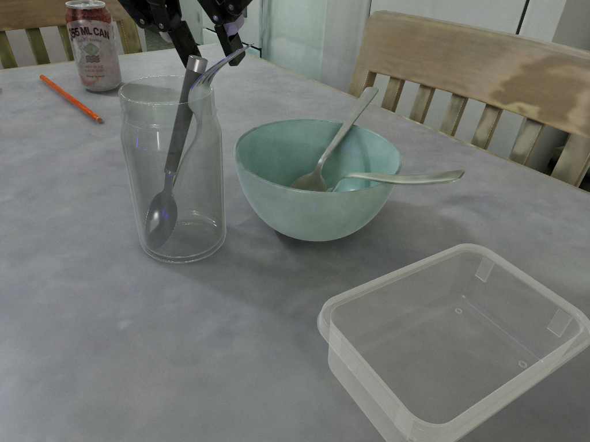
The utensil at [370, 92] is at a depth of 45.3 cm.
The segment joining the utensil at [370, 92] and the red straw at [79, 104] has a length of 42.7 cm.
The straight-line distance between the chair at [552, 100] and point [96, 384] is 62.2 cm.
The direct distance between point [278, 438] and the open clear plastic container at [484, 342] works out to 16.4 cm.
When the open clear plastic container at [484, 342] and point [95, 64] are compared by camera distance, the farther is point [95, 64].
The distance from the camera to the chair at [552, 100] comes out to 58.5 cm.
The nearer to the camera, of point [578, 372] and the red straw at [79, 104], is point [578, 372].
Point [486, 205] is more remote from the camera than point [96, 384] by 20.2 cm.
